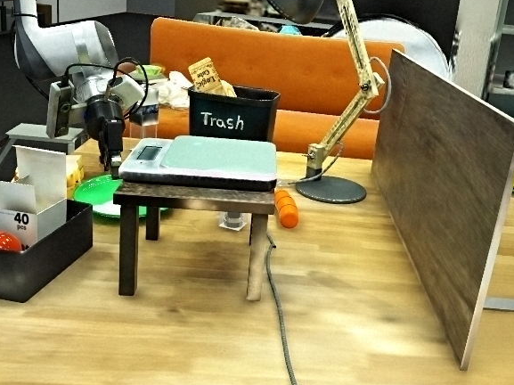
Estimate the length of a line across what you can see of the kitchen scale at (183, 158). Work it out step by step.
Actual size ≈ 19.8 cm
Edges: (127, 156), (277, 167)
Apparent size = √((277 − 127)² + (167 − 156)²) = 150 px
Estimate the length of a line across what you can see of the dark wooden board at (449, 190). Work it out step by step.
Actual size ≈ 36.2 cm
Edges: (449, 81), (449, 347)
Apparent size = 347 − 81 = 266 px
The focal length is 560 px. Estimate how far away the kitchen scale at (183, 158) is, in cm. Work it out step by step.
Distance from the camera = focal length × actual size ÷ apparent size = 560 × 19.8 ÷ 150 = 73.9 cm
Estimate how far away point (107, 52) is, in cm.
111.9
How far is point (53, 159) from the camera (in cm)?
78.4
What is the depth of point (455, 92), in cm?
77.9
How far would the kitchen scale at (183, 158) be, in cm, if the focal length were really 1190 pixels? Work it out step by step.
Distance from the camera = focal length × actual size ÷ apparent size = 1190 × 19.8 ÷ 150 = 157.1 cm
